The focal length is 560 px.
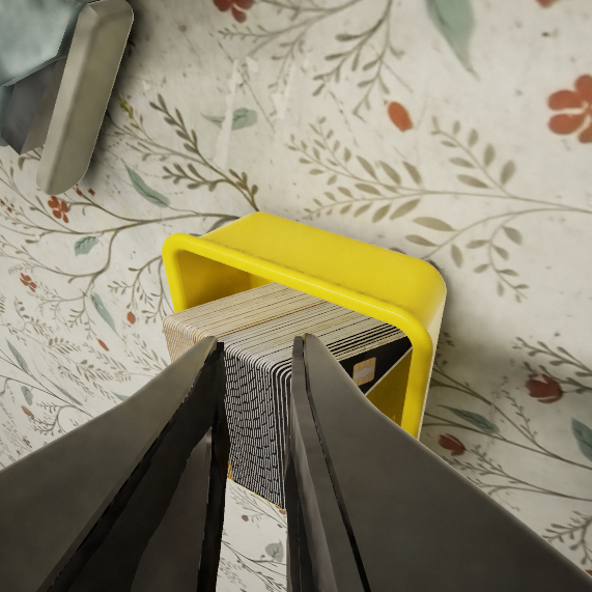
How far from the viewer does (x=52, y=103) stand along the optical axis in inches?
8.83

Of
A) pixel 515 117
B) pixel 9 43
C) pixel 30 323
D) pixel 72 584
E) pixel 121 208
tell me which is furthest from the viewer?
pixel 30 323

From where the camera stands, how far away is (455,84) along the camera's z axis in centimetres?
15.1

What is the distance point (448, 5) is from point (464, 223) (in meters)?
0.06

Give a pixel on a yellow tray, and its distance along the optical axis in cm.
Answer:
[323, 255], 18.2 cm

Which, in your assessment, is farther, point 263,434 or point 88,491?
point 263,434

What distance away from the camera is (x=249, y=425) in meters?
0.21

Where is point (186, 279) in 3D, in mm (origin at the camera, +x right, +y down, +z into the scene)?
(-39, -6, 199)

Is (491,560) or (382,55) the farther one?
(382,55)

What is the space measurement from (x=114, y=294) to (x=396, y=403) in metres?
0.18

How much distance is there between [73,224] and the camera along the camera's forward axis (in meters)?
0.29

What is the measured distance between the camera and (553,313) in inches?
6.81

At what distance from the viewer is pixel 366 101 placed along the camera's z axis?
16.7cm

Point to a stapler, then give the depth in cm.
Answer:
(46, 29), 18.7 cm

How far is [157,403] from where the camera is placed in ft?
0.23

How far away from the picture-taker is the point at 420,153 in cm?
16.7

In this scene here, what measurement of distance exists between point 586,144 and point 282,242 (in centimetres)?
9.3

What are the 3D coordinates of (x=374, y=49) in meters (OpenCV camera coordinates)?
(0.022, -0.069, 0.157)

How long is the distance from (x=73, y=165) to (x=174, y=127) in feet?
0.18
